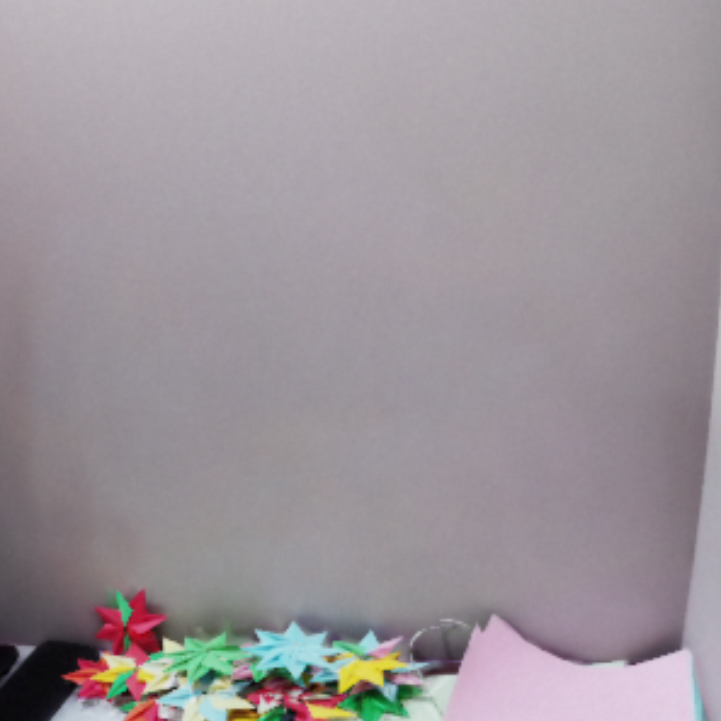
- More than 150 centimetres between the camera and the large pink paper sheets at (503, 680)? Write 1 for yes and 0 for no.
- 0
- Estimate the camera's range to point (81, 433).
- 73.5 centimetres
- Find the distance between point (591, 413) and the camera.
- 65.4 centimetres
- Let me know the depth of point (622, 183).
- 60.7 centimetres
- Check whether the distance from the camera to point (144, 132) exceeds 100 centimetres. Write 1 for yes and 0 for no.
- 0
